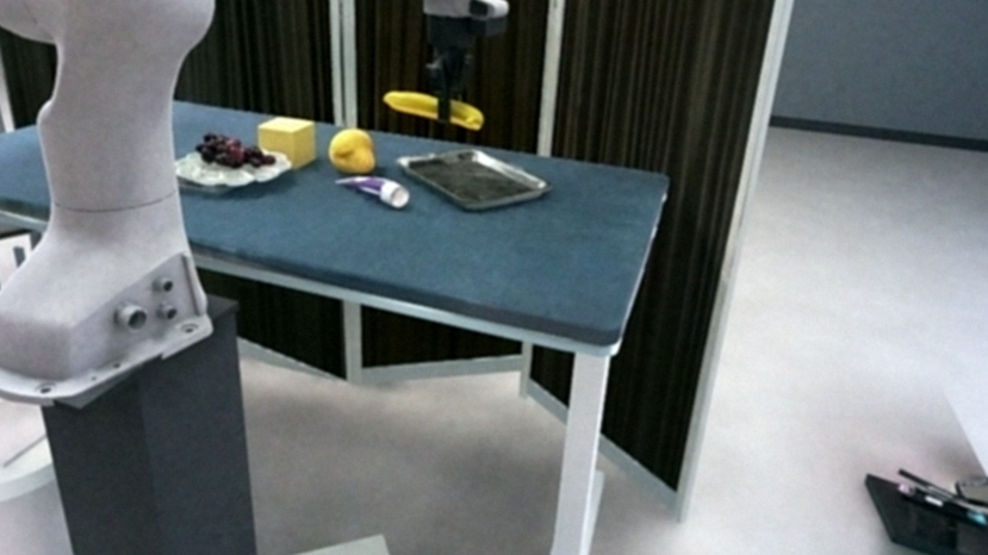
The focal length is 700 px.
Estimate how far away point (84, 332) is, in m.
0.619
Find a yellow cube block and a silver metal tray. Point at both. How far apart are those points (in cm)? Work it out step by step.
Yellow cube block: at (277, 131), depth ≈ 119.5 cm
Silver metal tray: at (463, 179), depth ≈ 121.1 cm
Gap across the image ≈ 32.7 cm
Depth gap = 121.1 − 119.5 = 1.6 cm
Straight-line distance = √(gap across the image² + depth gap²) = √(32.7² + 1.6²) = 32.7 cm
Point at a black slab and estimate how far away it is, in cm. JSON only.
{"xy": [930, 534], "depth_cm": 144.8}
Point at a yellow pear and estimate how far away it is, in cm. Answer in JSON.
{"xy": [360, 155], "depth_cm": 118.2}
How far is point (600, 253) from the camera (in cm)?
96.3
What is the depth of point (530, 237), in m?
0.998
